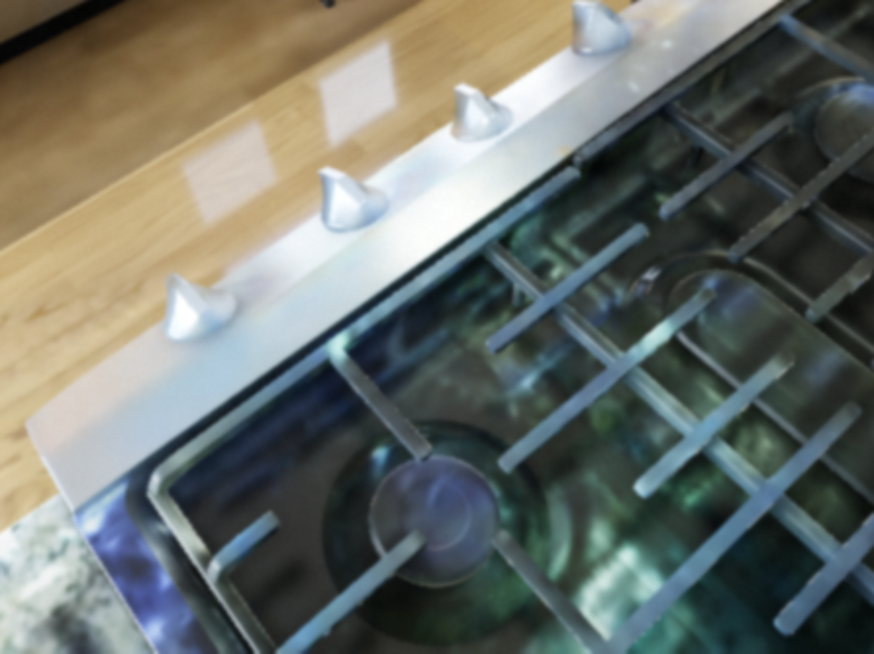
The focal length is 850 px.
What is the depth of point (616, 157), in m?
0.612
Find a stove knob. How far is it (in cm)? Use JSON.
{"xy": [616, 32], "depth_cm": 64.6}
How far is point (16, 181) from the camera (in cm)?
182.9
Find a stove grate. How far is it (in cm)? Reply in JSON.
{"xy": [696, 439], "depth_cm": 46.2}
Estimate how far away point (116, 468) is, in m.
0.479
